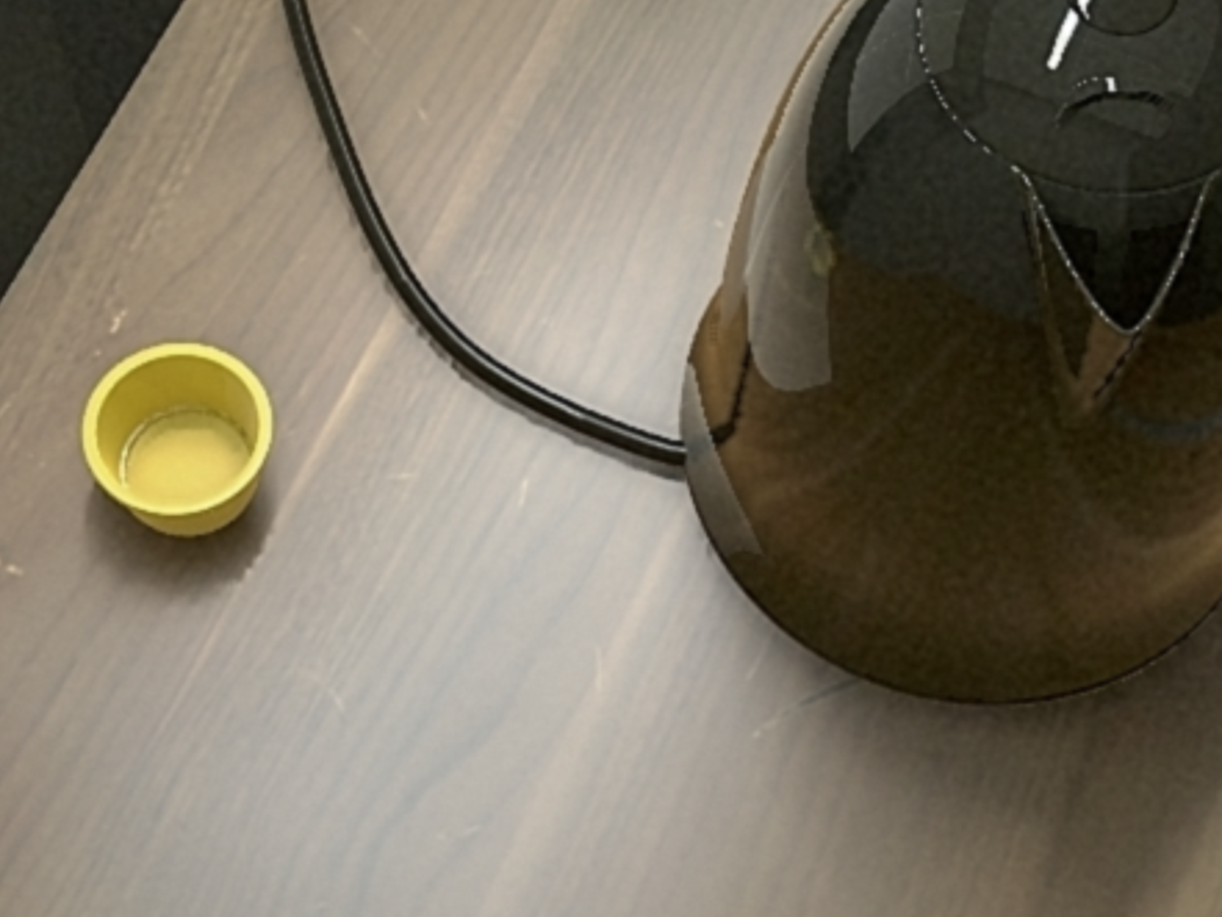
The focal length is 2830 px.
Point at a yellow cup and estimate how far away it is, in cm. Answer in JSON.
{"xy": [189, 469], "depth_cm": 83.7}
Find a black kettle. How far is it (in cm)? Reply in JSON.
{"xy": [1090, 364], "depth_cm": 64.4}
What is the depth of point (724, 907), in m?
0.787
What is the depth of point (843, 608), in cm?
79.0
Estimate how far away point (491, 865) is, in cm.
79.2
